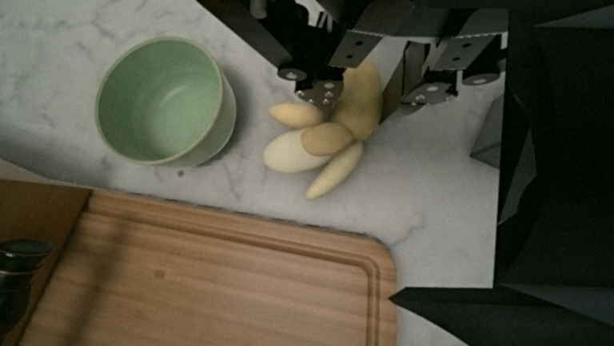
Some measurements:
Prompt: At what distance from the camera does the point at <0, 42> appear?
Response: around 297 millimeters

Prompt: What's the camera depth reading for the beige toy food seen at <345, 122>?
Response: around 180 millimeters

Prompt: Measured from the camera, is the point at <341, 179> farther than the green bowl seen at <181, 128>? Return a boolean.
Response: false

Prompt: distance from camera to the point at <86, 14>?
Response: around 290 millimeters

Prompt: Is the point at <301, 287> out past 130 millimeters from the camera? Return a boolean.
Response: true

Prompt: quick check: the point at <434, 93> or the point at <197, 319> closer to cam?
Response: the point at <434, 93>

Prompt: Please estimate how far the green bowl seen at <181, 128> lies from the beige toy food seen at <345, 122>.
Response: around 173 millimeters

